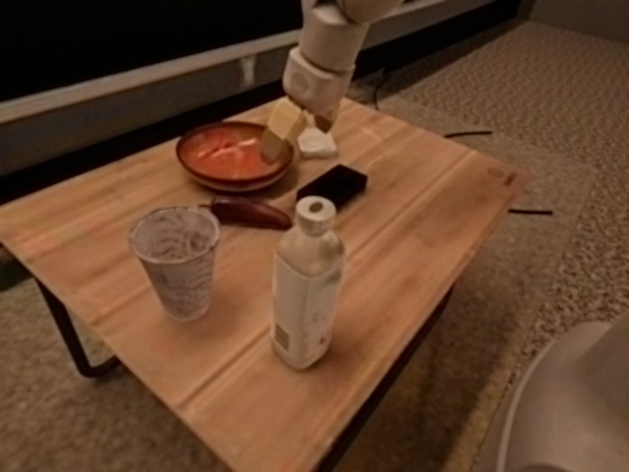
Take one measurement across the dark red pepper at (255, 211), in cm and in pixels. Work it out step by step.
Real size ≈ 14.4 cm
Edges: (198, 205), (289, 216)
Size in the image = √((289 - 198)² + (216 - 205)²) = 92 px
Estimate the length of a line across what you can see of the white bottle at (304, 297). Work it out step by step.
Real size ≈ 6.8 cm
Edges: (272, 296), (338, 299)
Size in the image = √((338 - 272)² + (299 - 296)²) = 66 px
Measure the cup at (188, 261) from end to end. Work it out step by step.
Real size ≈ 12.7 cm
Edges: (159, 208), (210, 300)
Size in the image = √((210 - 159)² + (300 - 208)²) = 105 px
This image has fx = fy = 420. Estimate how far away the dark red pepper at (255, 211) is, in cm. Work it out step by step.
Depth = focal length · real size / size in the image = 420 · 14.4 / 92 = 65.7 cm
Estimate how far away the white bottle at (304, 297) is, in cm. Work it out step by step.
Depth = focal length · real size / size in the image = 420 · 6.8 / 66 = 43.3 cm
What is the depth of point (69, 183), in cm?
70.7
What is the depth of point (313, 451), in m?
0.418
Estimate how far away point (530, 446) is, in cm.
66.7
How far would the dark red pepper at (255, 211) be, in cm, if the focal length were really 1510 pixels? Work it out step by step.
Depth = focal length · real size / size in the image = 1510 · 14.4 / 92 = 236.3 cm
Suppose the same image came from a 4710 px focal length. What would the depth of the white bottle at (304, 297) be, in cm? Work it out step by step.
Depth = focal length · real size / size in the image = 4710 · 6.8 / 66 = 485.3 cm
